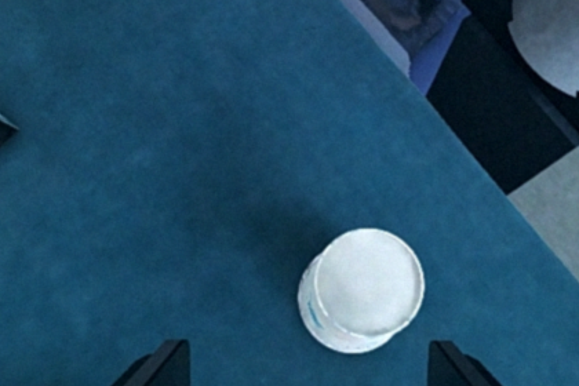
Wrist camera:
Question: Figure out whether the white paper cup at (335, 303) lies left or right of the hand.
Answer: right

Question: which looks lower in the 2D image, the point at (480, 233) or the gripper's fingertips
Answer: the gripper's fingertips

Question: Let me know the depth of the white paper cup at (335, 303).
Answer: 0.188 m

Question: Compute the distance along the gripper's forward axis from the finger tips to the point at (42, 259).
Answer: 0.126 m

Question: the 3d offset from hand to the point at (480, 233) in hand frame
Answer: right: 0.120 m, then up: 0.028 m, then forward: 0.134 m

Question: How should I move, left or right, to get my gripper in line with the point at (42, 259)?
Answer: left

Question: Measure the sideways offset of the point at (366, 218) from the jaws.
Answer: right: 0.039 m

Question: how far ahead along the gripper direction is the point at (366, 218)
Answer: 0.138 m

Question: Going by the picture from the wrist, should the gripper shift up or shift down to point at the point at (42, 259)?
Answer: up

